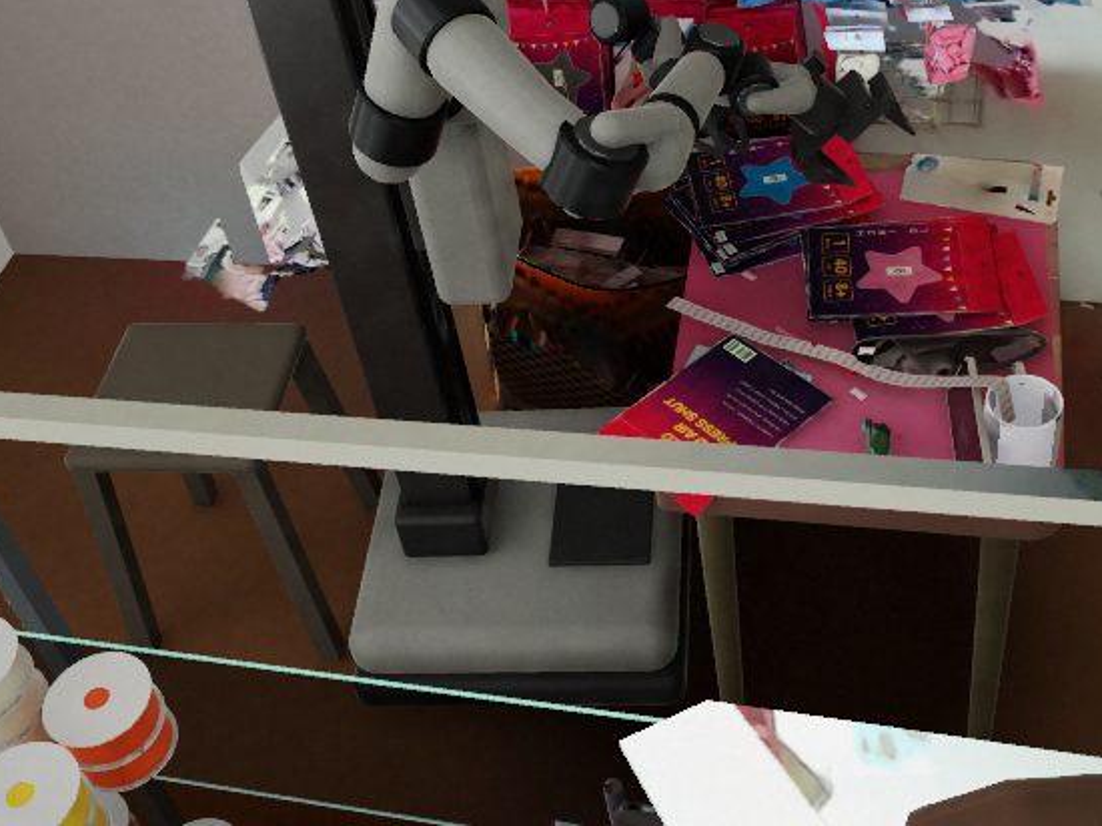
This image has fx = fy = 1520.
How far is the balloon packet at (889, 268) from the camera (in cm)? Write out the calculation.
Physical size ≈ 23.5 cm
Edge pixels: (807, 272), (995, 265)
Size in the image = sqrt((995 - 807)^2 + (272 - 265)^2) = 188 px
Depth = focal length * physical size / size in the image = 1520 * 23.5 / 188 = 190.0 cm
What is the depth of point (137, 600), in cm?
234.7
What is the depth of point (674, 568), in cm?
221.0
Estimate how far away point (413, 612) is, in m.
2.185
